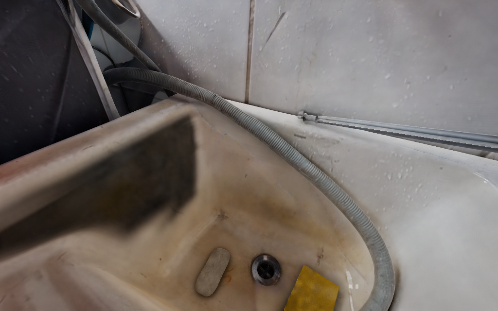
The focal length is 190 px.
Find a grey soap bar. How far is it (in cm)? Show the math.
Position in the image: (211, 273)
Edges: (203, 267), (221, 276)
Span in pixels = √((221 - 203)² + (276 - 267)²) = 20 px
Actual span ≈ 4.0 cm
Distance = focal length · actual span / span in pixels = 190 · 4.0 / 20 = 38.0 cm
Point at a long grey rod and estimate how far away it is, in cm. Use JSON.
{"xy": [412, 133], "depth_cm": 24.0}
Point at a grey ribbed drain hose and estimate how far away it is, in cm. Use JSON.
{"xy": [367, 228], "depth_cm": 28.2}
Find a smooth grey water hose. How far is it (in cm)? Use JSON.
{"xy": [120, 37], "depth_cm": 28.8}
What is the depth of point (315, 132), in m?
0.305
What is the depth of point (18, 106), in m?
0.220
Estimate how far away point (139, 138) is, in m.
0.280
